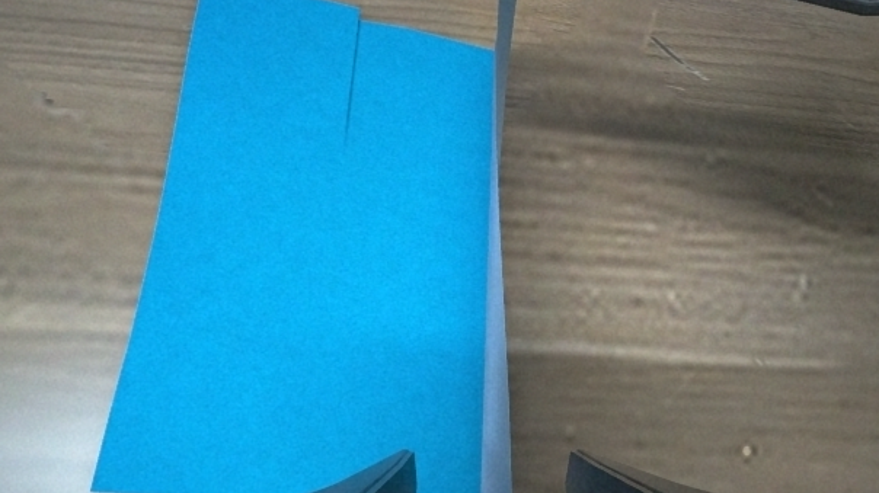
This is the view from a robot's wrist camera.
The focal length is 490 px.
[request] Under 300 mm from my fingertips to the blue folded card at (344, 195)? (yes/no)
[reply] yes
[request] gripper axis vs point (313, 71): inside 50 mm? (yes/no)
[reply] no
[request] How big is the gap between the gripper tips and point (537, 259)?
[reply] 131 mm
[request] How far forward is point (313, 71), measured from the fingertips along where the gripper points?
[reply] 171 mm
